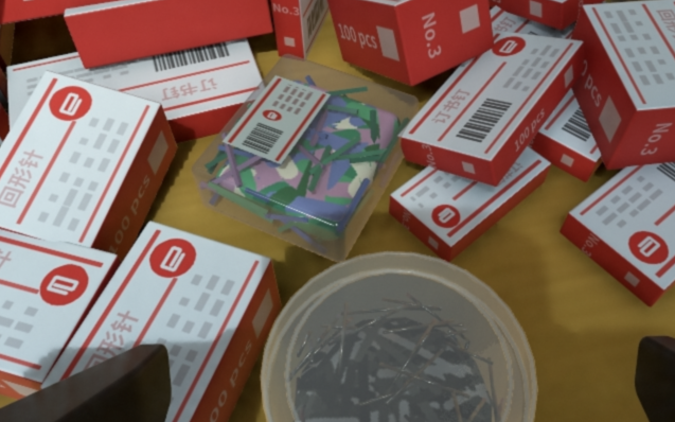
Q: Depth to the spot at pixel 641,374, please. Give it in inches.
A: 4.1 in
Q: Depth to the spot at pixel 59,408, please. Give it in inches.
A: 3.0 in
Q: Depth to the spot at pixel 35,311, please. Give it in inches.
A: 6.6 in
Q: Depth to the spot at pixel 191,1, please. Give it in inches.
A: 9.2 in
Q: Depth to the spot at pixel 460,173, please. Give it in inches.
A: 8.1 in
